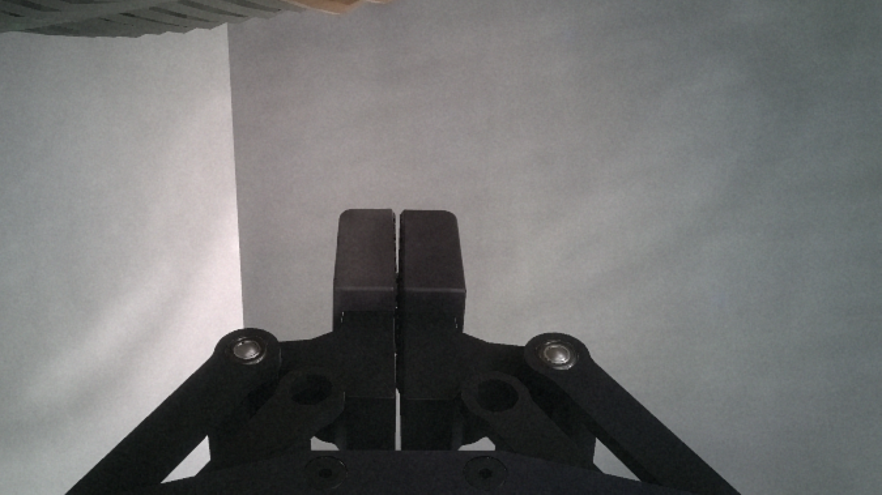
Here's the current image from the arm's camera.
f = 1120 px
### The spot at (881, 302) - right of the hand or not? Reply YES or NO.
YES.

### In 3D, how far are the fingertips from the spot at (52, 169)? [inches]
8.7in.

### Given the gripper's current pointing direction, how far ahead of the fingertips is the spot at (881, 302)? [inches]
7.2in.

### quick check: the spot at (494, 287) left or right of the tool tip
Right.

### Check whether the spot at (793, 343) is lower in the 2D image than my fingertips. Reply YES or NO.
YES.

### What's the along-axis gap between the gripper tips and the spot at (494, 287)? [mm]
254mm.

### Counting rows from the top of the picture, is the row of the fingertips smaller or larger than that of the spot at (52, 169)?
Larger.

